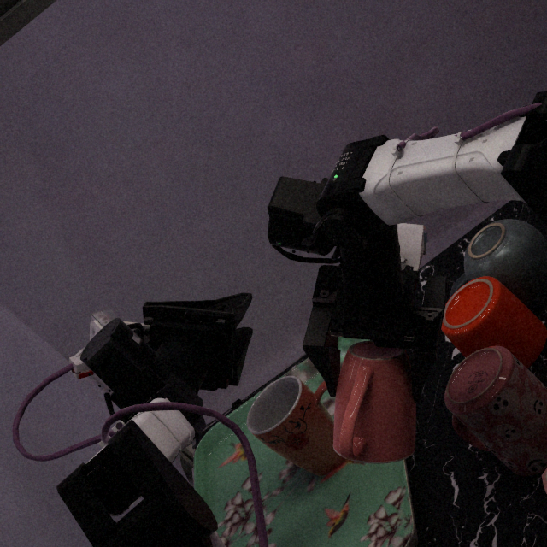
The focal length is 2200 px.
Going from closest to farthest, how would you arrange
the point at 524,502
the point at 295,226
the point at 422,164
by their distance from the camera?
the point at 422,164, the point at 295,226, the point at 524,502

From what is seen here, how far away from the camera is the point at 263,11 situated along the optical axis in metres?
2.516

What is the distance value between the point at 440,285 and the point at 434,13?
0.486 metres

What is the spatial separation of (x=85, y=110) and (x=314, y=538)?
1.848 feet

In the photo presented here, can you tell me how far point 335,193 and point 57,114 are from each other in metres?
0.667

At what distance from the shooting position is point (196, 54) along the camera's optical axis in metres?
2.537

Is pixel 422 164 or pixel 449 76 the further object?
pixel 449 76

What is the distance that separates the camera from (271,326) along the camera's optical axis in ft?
9.010

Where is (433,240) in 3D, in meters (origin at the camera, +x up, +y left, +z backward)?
(0.040, -0.196, -2.696)

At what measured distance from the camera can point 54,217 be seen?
264.1 centimetres

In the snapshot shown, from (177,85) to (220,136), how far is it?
0.084 metres

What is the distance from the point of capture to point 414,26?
2.545 metres

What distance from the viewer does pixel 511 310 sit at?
2.380 m

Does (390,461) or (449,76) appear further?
(449,76)

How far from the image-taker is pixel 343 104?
101.90 inches

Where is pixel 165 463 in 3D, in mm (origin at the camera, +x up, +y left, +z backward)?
(-168, 96, -1945)

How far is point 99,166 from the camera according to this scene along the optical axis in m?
2.606

